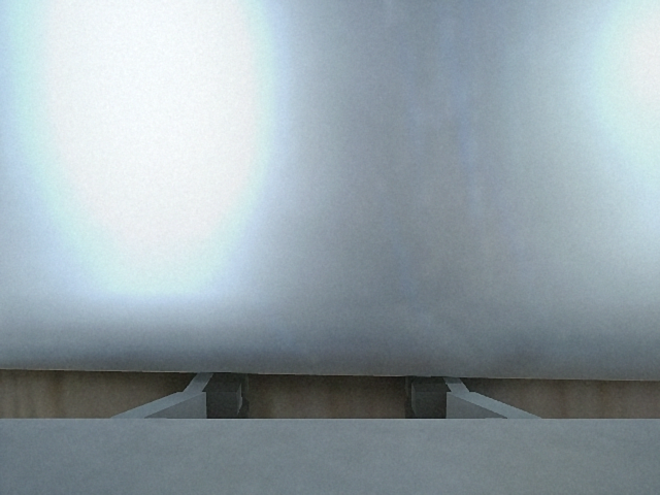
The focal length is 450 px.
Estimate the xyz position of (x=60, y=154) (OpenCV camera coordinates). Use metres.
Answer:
(-0.072, -0.025, 0.121)

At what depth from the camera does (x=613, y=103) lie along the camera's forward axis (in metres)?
0.13

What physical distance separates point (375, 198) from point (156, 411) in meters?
0.08

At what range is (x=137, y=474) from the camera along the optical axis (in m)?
0.07

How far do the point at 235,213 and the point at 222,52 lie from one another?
1.76 inches

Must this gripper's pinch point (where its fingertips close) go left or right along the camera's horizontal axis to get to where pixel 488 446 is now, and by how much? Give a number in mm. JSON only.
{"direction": "right", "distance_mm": 28}

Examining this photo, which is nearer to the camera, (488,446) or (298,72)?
(488,446)

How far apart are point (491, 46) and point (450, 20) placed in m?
0.01

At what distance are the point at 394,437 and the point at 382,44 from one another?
100 mm

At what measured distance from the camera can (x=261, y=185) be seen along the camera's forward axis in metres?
0.12

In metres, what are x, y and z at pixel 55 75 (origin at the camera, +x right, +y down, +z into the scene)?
(-0.074, -0.046, 0.122)

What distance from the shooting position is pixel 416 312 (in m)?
0.12

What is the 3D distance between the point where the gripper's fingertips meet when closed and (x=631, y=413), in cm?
9.7

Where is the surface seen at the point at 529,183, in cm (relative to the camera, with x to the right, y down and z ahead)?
(5.5, -1.8, 12.4)

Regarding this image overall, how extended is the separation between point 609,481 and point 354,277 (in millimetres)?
70

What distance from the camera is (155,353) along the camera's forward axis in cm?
12.0

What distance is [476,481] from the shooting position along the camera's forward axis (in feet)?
0.22

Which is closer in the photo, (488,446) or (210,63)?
(488,446)

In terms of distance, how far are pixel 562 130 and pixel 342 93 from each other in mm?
62

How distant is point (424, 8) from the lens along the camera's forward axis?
12.6 cm

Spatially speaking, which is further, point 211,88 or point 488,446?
point 211,88

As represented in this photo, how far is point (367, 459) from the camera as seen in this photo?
0.241 ft

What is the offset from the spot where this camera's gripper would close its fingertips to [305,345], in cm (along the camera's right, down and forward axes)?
(-0.5, -1.9, -2.0)

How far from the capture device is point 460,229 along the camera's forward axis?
0.12 meters
